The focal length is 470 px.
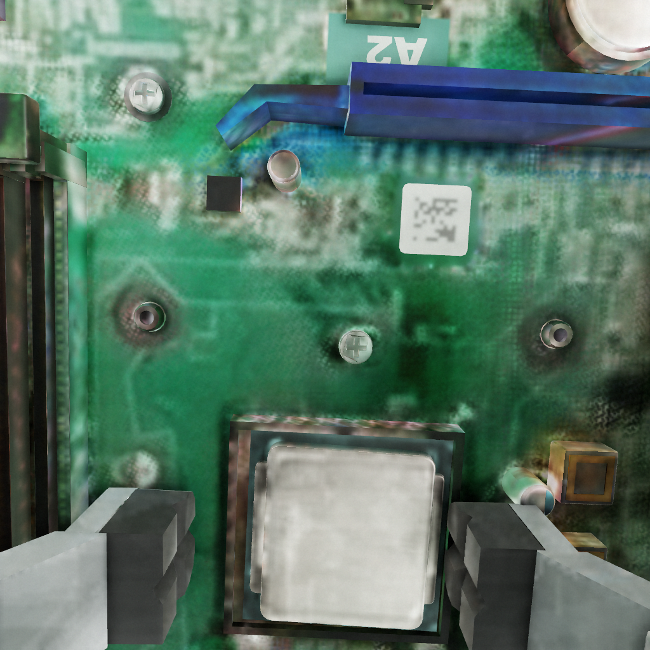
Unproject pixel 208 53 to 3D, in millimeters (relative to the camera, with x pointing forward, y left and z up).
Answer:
(82, 20, 47)

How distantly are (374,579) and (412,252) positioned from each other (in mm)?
59

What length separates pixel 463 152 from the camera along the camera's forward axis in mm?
85

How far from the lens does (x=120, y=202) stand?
3.33 inches

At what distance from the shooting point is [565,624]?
6.5cm

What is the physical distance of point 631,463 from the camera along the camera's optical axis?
0.091 metres

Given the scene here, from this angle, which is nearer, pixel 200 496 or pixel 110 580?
pixel 110 580

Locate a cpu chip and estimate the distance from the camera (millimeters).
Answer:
(386, 525), 84 millimeters

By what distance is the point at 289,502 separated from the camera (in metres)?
0.084

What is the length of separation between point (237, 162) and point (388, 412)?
0.053m

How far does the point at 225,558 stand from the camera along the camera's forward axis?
0.092m

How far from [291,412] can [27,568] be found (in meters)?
0.045

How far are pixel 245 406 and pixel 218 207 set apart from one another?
3.7cm

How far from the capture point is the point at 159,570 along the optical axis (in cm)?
7.0

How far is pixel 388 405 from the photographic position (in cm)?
8.9

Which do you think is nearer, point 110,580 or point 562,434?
point 110,580

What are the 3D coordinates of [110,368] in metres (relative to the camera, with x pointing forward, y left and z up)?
(0.088, 0.040, -0.008)
